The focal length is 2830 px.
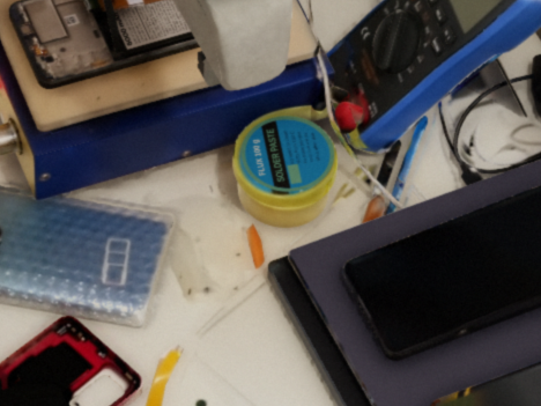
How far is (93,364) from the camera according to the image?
1.770m

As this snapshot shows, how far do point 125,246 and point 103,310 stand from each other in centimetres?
4.9

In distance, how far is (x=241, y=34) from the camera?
157.6 centimetres

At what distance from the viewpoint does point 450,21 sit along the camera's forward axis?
182.1cm

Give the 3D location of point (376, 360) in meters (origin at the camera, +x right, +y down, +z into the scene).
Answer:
(0.065, 0.097, 1.751)

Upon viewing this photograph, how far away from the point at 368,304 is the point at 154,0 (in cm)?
24.9

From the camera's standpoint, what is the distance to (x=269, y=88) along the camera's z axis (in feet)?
6.005

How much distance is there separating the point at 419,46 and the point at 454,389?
0.772ft

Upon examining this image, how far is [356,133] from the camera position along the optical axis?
1.860 metres

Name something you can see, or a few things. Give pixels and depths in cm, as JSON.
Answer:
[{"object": "blue multimeter", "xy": [387, 75], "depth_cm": 185.1}]

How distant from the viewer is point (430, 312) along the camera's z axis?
5.780ft

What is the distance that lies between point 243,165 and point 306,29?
0.100 meters

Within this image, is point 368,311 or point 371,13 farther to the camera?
point 371,13

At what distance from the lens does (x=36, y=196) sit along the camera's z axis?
71.94 inches

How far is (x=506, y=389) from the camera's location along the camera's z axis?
1.729 m

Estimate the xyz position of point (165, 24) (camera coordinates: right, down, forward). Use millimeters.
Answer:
(-67, -115, 1826)
